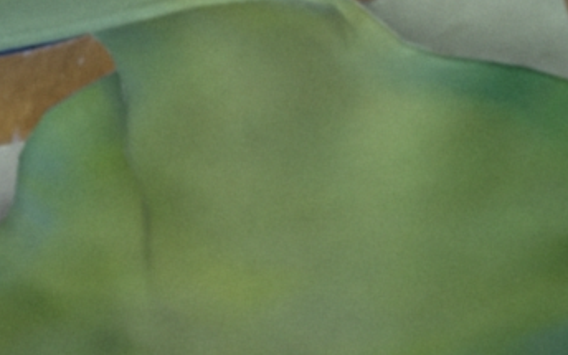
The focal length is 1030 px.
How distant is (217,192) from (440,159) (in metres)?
0.02

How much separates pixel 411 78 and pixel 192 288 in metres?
0.03

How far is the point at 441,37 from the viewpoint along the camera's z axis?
10.2cm

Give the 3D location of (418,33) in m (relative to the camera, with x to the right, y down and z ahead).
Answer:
(0.013, -0.014, 0.101)

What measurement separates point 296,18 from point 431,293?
3.1 centimetres

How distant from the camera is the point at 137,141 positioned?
0.08m

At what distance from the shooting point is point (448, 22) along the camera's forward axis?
10.0cm

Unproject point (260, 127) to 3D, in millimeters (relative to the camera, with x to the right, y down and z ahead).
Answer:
(-2, -4, 78)

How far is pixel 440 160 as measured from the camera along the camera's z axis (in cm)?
8.1

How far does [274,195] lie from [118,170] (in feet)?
0.04

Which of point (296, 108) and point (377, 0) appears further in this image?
point (377, 0)

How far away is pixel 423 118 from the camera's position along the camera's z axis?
3.06 inches

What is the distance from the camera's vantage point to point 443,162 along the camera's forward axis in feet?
0.27

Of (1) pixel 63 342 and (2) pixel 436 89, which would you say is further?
(1) pixel 63 342

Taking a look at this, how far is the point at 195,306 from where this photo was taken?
0.09 metres

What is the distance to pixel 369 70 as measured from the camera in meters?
0.07

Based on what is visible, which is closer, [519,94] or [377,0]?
[519,94]
